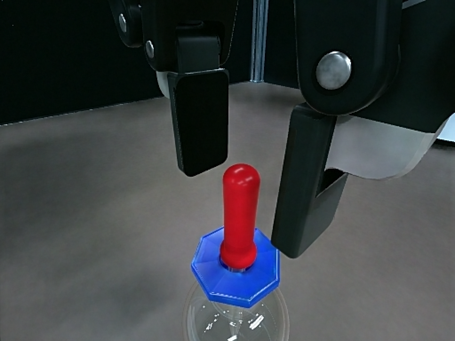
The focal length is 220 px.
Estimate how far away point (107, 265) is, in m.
0.203
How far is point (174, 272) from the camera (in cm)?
19.8
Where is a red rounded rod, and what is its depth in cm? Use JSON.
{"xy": [235, 243], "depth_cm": 8.2}
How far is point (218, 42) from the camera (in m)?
0.073
